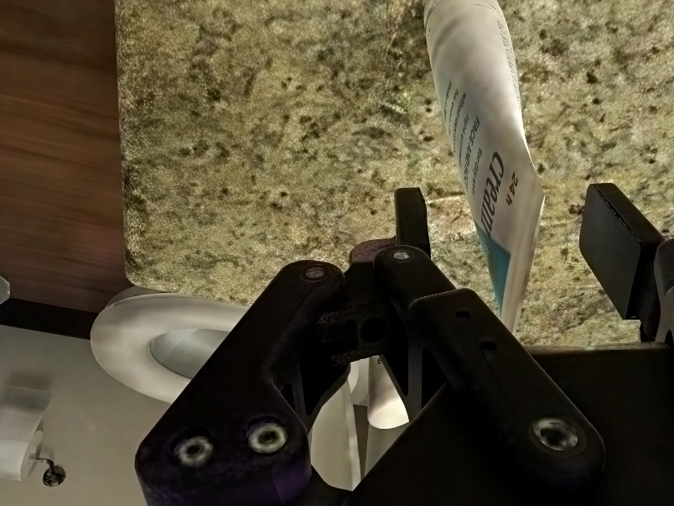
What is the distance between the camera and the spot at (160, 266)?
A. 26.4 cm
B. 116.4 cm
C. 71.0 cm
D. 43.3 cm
D. 43.3 cm

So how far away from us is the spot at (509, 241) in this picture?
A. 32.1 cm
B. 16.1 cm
B. 16.1 cm

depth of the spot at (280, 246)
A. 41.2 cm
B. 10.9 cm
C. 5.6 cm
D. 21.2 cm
A. 41.2 cm

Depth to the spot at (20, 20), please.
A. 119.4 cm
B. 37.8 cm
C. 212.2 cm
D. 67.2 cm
A. 119.4 cm

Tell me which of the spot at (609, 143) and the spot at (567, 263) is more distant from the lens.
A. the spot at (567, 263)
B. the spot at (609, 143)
A. the spot at (567, 263)

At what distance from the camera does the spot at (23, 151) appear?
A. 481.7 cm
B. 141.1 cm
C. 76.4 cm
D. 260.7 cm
B. 141.1 cm

